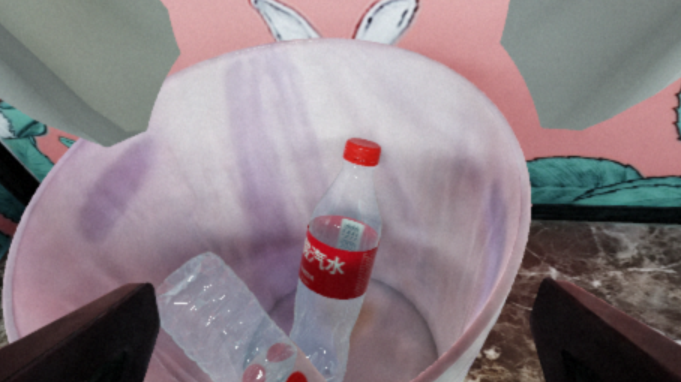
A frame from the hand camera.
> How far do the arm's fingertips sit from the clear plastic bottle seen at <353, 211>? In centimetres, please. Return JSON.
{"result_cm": 23.0}
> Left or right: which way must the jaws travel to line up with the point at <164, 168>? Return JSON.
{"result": "left"}
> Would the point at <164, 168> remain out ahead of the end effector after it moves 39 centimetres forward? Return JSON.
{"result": false}
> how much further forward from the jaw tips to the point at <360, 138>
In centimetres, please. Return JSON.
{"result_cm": 24.8}
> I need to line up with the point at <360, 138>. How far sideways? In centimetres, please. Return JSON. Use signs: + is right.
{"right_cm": 1.7}
